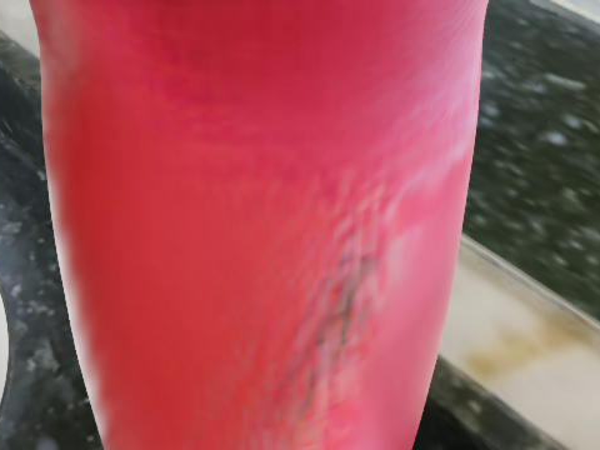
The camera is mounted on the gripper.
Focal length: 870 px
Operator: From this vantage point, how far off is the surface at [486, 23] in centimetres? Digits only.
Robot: 26.3
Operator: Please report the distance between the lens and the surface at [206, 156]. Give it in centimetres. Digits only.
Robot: 7.5
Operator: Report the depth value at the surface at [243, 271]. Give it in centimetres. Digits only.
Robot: 7.9
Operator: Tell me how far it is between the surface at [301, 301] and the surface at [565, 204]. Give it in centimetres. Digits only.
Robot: 21.8
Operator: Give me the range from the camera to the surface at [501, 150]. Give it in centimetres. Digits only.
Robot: 28.8
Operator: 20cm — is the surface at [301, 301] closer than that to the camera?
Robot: yes
